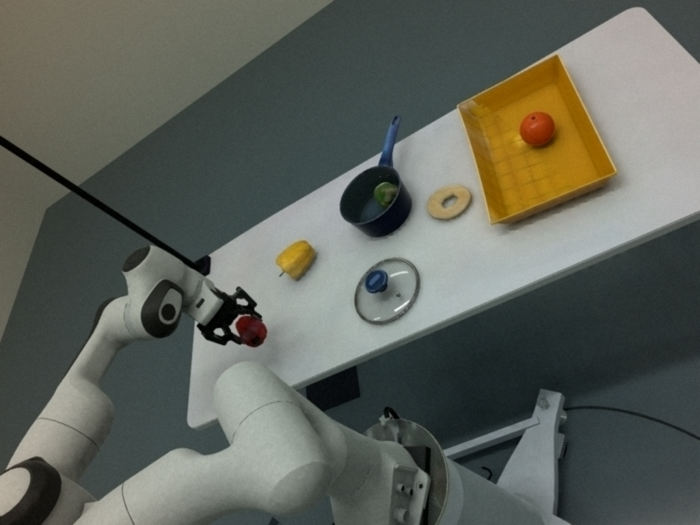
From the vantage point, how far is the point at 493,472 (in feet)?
5.414

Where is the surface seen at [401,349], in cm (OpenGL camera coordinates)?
(19.8, -33.4, -206.2)

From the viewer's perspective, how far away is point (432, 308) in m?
1.152

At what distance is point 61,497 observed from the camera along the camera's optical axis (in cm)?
72.1

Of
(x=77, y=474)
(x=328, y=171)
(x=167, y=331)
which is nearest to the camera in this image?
(x=77, y=474)

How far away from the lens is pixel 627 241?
3.238ft

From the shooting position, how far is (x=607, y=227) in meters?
1.022

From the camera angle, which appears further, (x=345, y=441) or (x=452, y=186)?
(x=452, y=186)

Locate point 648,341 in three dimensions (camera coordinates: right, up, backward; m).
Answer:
(0.882, -0.233, -1.592)

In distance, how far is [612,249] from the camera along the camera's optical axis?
3.278ft

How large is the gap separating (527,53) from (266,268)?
5.679ft

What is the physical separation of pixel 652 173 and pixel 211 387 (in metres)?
1.132

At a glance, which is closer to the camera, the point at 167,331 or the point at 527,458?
the point at 167,331

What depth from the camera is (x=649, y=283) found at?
5.489ft

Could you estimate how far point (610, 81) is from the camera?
119.1 centimetres

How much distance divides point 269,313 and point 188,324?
162.4 centimetres

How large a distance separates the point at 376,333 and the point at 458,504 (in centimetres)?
37.9
